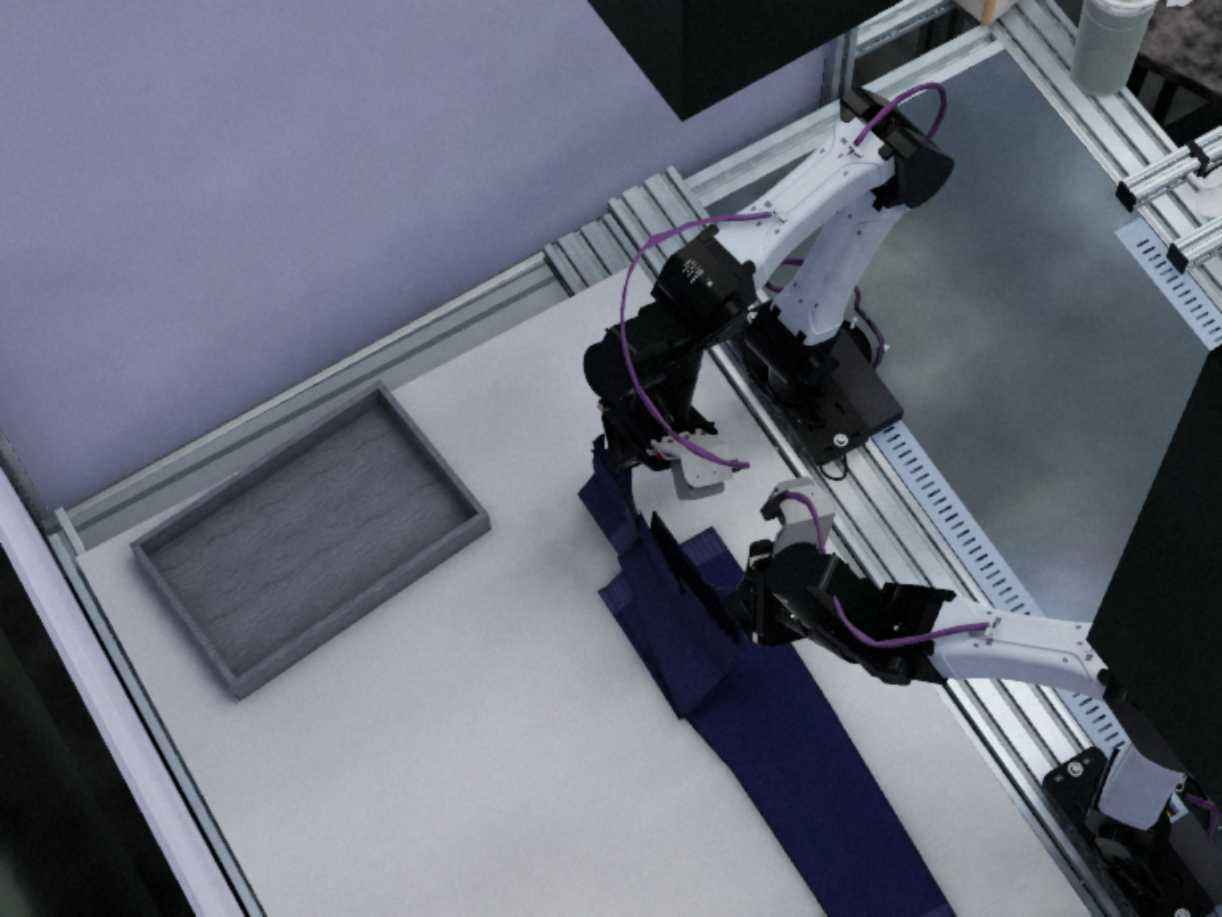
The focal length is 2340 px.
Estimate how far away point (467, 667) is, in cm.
244.6
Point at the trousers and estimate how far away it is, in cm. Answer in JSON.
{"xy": [820, 801], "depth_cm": 236.8}
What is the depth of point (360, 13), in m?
2.138
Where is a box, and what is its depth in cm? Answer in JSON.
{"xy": [244, 553], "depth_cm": 250.4}
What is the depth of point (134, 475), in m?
2.585
